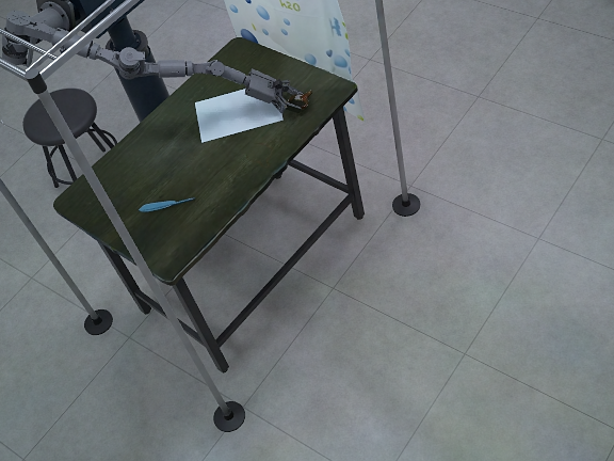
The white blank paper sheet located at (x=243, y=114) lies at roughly 3.07 m from the camera.
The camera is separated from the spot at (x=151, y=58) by 3.27 m.
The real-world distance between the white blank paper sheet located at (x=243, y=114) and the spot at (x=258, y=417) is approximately 1.11 m.
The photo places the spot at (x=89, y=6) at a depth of 2.92 m.
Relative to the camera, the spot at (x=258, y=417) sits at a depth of 3.16 m.
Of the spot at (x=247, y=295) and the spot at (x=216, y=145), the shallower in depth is the spot at (x=216, y=145).
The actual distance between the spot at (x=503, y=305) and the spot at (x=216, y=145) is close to 1.24 m.
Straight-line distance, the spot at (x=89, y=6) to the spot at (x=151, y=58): 0.39 m.
